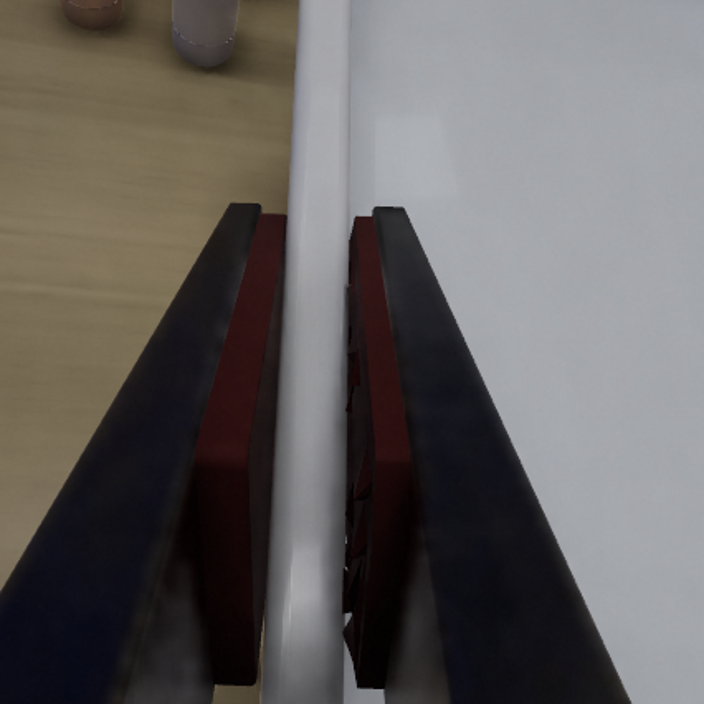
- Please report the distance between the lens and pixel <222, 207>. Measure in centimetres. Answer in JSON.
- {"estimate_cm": 24.9}
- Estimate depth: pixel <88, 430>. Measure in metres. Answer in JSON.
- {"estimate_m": 0.206}
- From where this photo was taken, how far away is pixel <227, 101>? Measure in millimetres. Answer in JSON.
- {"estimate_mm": 268}
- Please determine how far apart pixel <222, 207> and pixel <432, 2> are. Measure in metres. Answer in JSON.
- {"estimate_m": 0.105}
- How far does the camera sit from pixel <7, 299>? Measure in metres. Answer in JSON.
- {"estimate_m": 0.215}
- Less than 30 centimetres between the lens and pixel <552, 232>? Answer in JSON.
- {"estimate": true}
